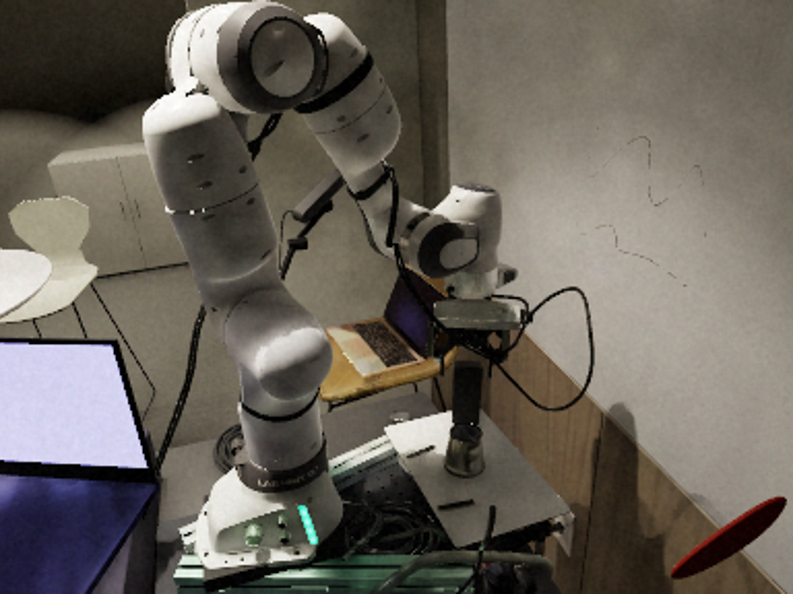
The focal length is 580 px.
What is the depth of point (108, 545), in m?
0.787
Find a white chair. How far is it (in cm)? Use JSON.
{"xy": [42, 302], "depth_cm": 231.0}
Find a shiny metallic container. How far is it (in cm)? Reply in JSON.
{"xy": [461, 450], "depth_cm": 95.9}
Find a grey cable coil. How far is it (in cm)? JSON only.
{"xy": [364, 516], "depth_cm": 95.7}
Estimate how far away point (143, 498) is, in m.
0.865
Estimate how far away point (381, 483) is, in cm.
103.8
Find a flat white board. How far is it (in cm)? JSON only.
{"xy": [523, 498], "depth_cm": 92.9}
